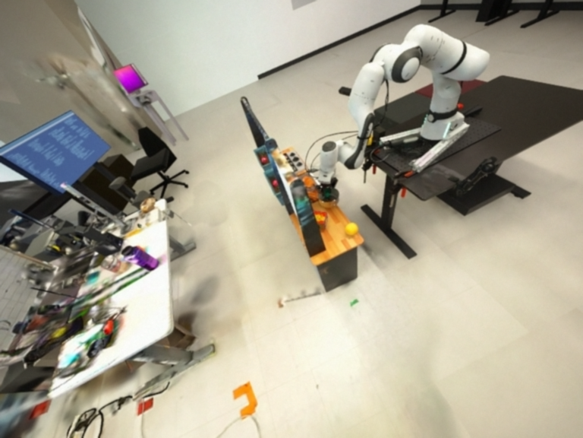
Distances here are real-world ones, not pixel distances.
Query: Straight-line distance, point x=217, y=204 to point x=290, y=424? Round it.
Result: 2.1 metres
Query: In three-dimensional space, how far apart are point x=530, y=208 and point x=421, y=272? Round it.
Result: 1.0 metres
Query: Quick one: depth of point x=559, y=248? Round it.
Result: 1.3 metres
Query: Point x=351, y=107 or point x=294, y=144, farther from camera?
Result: point x=294, y=144
